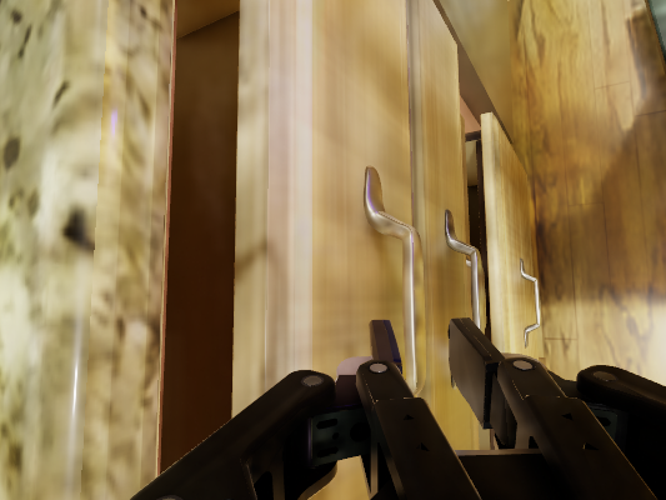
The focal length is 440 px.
Operator: closest to cam between the point at x=261, y=200 and the point at x=56, y=408?
Robot: point at x=56, y=408
Operator: Is the point at x=425, y=473 more remote from the camera than the point at x=228, y=414? Return a boolean.
Robot: False
Operator: What depth would a depth sensor at the camera report for the point at x=213, y=139, in m? Just the number.
Robot: 0.323
Operator: How far is the point at x=425, y=473 to the point at x=261, y=200, in m? Just the number.
Robot: 0.097
Operator: Looking at this photo, what's the depth of the point at x=3, y=236, in m? Just the number.
Robot: 0.114
Operator: Estimate the camera's range to the point at x=300, y=458. I need it in m. Just the number.
Robot: 0.112
